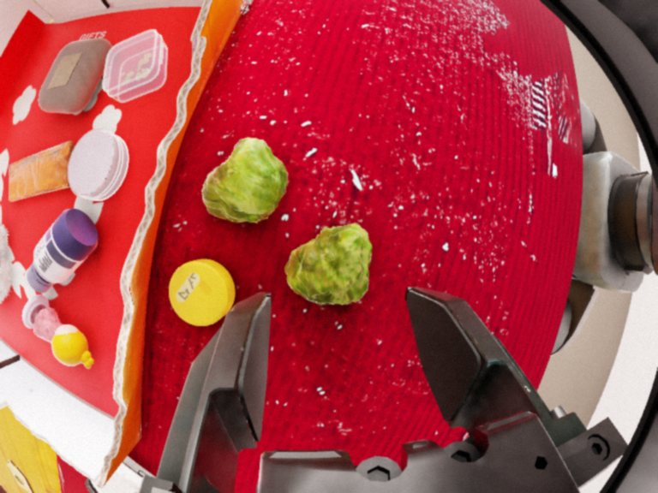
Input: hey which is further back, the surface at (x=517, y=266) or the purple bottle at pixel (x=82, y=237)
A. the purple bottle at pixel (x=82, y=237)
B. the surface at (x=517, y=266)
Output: B.
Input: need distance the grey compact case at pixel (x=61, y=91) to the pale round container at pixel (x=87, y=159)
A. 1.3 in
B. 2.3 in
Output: B.
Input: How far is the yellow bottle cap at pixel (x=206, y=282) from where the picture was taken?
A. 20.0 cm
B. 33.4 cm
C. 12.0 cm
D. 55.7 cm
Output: C.
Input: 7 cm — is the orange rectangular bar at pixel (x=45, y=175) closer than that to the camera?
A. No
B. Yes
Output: A.
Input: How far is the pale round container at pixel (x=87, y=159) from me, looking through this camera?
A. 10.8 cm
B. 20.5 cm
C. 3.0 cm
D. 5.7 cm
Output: A.
